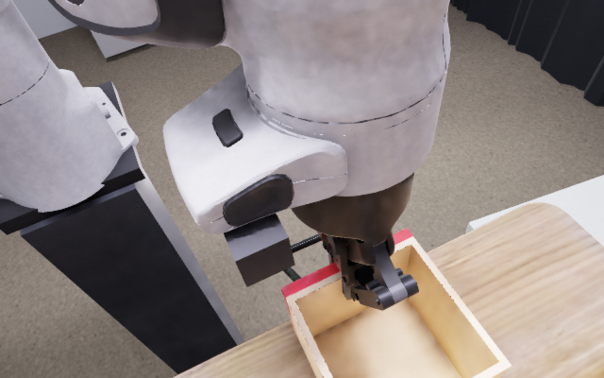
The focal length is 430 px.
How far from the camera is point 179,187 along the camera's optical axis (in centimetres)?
18.6

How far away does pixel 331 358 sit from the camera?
0.38m

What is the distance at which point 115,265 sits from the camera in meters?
0.62

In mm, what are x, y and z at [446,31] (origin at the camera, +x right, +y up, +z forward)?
(55, 60, 165)

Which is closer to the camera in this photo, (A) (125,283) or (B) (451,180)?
(A) (125,283)

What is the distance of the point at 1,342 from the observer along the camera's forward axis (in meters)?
1.36

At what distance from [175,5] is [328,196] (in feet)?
0.32

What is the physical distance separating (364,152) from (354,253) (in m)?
0.11

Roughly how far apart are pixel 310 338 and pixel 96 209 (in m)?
0.35

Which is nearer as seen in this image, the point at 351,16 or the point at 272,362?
the point at 351,16

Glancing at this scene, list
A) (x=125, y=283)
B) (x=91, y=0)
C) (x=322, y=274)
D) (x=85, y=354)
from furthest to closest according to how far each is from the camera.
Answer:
(x=85, y=354) > (x=125, y=283) > (x=322, y=274) > (x=91, y=0)

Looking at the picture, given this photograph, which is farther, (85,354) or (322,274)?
(85,354)

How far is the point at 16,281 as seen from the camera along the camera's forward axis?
1.50 metres

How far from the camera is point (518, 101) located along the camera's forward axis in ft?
5.88

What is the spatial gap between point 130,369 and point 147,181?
837 mm

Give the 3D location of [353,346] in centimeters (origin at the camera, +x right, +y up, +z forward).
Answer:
(4.6, -13.9, 38.3)

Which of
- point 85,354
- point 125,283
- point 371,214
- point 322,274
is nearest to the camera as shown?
point 371,214

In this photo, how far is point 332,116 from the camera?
0.520 feet

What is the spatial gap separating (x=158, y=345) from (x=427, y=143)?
2.571ft

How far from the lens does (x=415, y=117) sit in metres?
0.17

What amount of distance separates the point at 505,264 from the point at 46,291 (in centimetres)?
150.9

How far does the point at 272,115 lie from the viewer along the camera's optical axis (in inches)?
6.85

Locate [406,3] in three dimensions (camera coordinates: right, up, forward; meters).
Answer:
(0.031, 0.055, 0.127)
